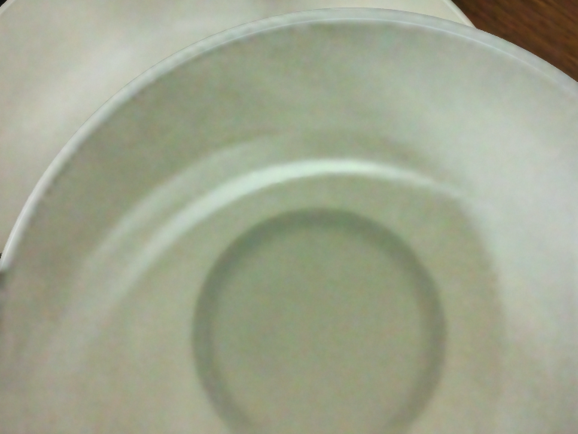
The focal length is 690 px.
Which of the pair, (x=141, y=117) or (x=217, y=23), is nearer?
(x=141, y=117)

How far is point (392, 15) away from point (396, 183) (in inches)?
2.06

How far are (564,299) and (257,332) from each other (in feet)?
0.232

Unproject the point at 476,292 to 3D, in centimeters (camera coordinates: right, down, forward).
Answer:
(3.5, 1.4, 12.8)

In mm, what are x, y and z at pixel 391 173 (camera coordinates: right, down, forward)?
(18, -7, 119)

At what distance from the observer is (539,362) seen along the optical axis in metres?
0.106

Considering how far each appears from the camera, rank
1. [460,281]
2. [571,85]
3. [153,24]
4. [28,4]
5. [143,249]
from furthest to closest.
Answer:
1. [153,24]
2. [28,4]
3. [460,281]
4. [143,249]
5. [571,85]

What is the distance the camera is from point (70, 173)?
2.87 inches

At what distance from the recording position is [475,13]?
0.279 metres

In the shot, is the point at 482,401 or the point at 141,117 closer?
the point at 141,117

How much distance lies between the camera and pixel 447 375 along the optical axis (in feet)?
0.465

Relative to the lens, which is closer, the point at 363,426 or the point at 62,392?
the point at 62,392

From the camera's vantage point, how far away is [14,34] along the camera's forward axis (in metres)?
0.232

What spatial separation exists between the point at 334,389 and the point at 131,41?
169 millimetres

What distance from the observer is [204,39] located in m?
0.073

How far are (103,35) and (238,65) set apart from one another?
7.71 inches

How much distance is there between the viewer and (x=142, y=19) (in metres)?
0.259

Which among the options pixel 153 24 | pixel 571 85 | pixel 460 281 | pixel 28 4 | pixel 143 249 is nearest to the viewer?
pixel 571 85

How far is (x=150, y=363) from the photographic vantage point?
11.8 cm

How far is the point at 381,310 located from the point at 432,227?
28mm

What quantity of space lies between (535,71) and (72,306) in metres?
0.061

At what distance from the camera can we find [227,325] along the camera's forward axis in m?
0.150

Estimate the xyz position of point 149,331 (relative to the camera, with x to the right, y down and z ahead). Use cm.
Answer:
(-2.4, 2.0, 11.8)
